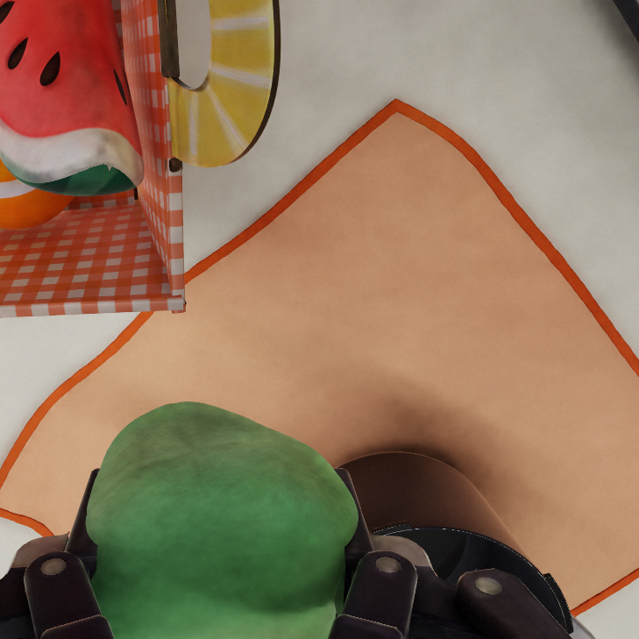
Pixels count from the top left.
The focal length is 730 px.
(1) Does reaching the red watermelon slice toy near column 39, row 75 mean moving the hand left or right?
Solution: left
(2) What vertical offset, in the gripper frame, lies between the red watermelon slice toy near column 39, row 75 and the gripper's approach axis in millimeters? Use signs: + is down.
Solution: -107
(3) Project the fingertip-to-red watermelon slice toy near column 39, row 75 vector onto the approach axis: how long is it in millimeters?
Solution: 62
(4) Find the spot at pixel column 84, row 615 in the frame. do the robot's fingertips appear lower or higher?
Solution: higher
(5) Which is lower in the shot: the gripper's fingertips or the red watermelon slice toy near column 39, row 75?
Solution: the gripper's fingertips
